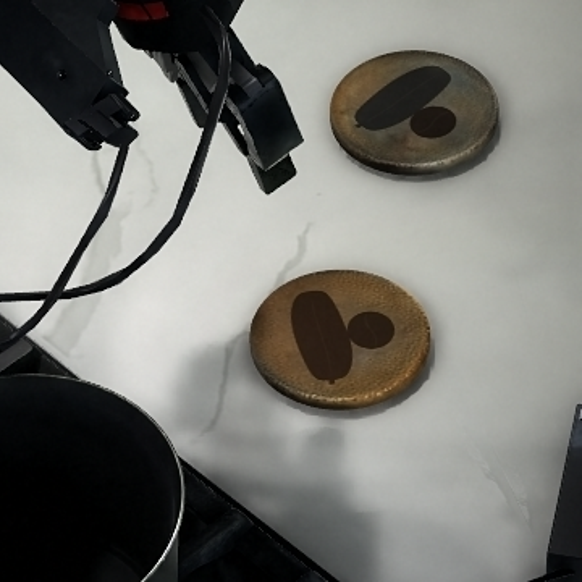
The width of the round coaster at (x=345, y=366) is 10 centimeters.
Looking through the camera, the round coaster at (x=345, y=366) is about 189 centimeters away.
